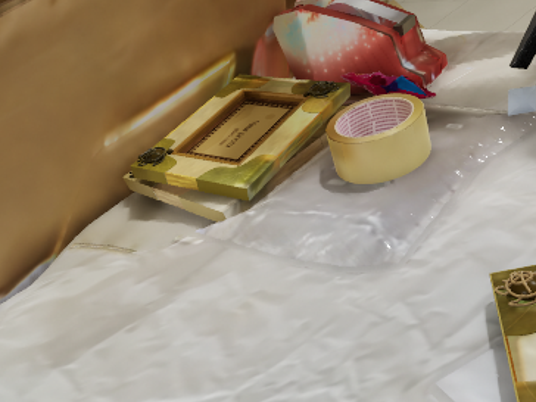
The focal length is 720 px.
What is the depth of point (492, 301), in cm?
53.0
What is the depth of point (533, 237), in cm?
57.4
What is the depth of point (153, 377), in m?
0.581
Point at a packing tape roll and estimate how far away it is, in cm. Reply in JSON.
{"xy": [368, 143], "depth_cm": 65.7}
